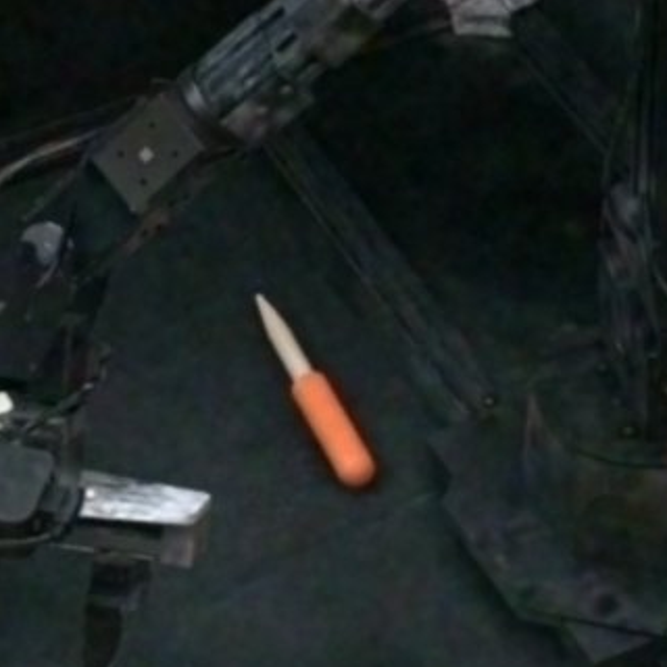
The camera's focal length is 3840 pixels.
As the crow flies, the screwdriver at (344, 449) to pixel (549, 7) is 39 cm.
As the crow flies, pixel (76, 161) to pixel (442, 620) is 43 cm.
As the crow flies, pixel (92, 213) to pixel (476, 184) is 50 cm.
